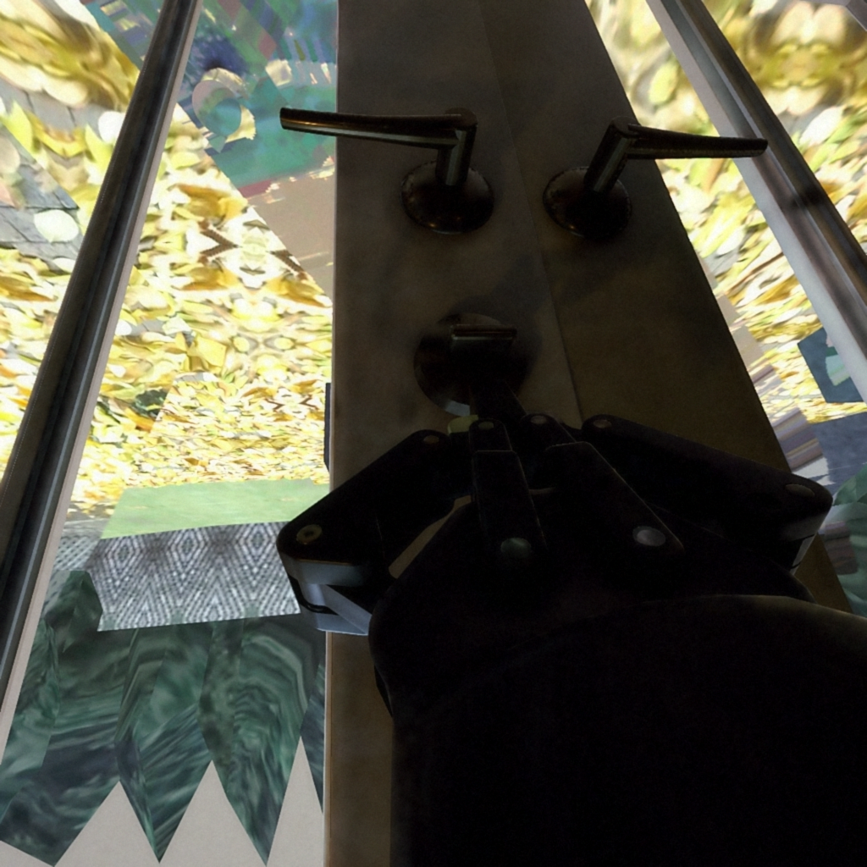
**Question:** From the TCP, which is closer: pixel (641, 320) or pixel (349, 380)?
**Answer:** pixel (349, 380)

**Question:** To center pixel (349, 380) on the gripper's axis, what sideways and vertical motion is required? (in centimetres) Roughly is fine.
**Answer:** 7 left / 1 down

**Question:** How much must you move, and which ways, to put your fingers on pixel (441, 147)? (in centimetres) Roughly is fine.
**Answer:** 1 left / 11 up / 14 forward

